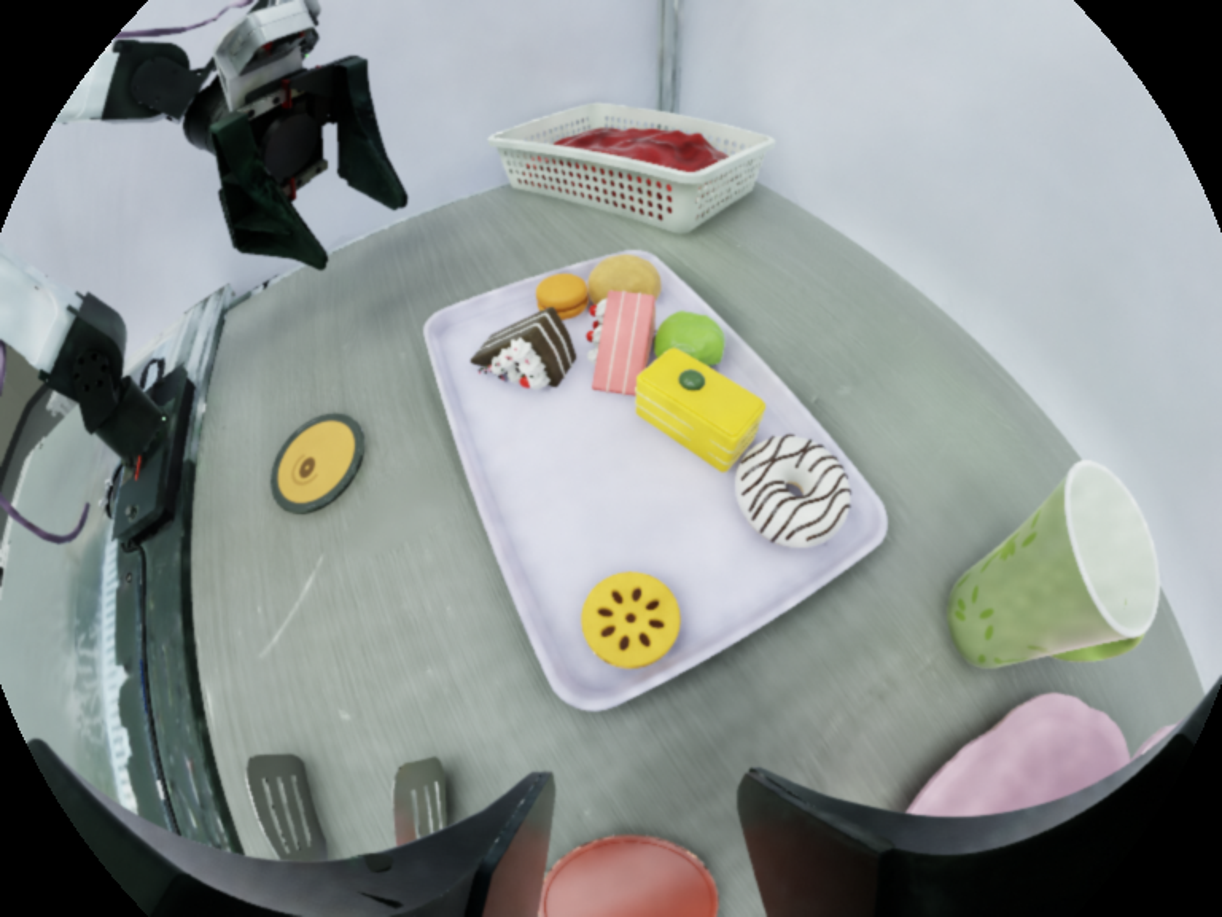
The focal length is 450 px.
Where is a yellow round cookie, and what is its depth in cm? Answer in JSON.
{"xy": [626, 620], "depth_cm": 20.1}
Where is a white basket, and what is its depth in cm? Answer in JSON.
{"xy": [681, 180], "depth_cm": 34.7}
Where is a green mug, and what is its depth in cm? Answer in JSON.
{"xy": [1070, 570], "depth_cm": 10.6}
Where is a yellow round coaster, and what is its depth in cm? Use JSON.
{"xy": [303, 457], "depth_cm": 26.9}
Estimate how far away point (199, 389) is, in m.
0.330
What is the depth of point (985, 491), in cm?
24.3
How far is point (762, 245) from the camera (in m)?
0.403
